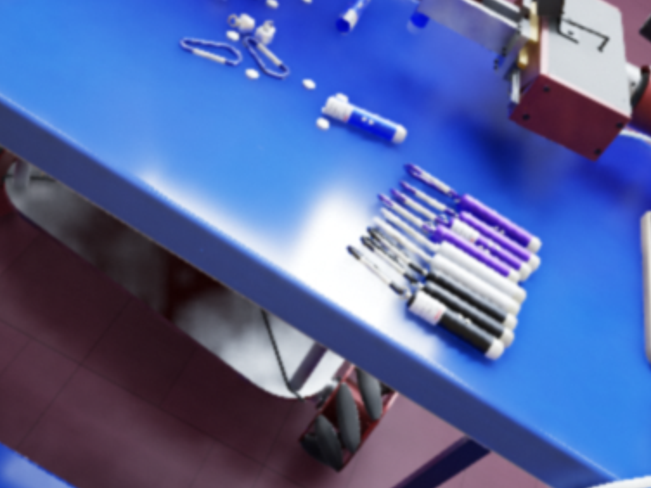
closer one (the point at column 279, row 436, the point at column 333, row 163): the point at column 333, row 163
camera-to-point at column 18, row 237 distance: 54.1 inches
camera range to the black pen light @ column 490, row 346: 20.7 inches
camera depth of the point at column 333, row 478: 51.3 inches
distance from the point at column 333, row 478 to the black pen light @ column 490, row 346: 32.8 inches
